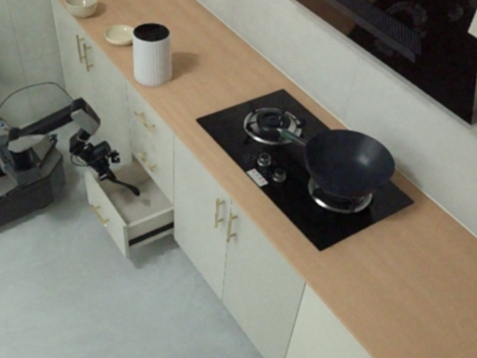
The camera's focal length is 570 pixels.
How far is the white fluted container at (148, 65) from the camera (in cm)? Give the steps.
True span ≈ 24.3 cm
Edges: (151, 22), (153, 85)
Apparent span = √((153 − 151)² + (85 − 22)²) = 63 px
Distance from the camera = focal length × true span ÷ apparent span = 570 × 24.3 ÷ 63 = 219.9 cm
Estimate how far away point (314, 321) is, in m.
1.793
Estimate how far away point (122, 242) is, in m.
2.487
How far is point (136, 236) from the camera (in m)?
2.519
